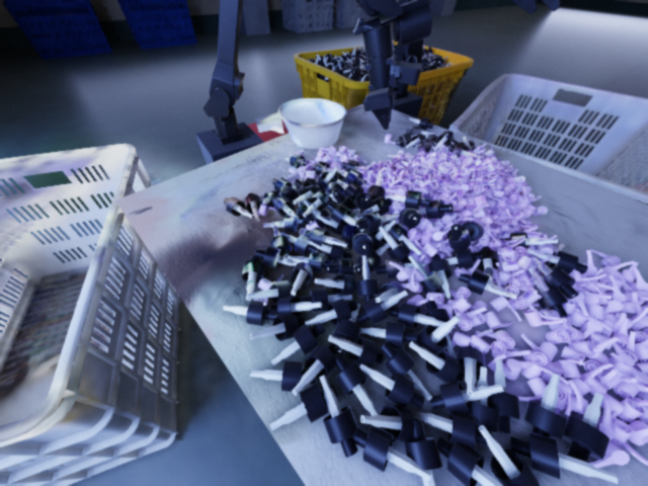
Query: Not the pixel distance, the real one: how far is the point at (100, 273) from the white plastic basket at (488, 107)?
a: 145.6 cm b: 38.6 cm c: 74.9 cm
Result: a
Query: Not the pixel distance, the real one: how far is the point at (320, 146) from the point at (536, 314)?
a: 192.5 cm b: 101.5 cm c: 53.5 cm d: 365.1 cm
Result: c
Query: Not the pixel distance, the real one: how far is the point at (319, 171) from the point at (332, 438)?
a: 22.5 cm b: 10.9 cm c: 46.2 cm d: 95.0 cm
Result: c
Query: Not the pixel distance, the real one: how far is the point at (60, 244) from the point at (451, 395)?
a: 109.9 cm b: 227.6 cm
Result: a
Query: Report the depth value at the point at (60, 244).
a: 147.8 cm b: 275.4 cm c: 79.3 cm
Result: c
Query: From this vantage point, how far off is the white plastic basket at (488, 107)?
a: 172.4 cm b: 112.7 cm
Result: b
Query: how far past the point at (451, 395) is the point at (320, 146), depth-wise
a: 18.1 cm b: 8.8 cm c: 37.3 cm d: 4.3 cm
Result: c
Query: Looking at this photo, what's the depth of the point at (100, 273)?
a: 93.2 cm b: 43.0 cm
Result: b
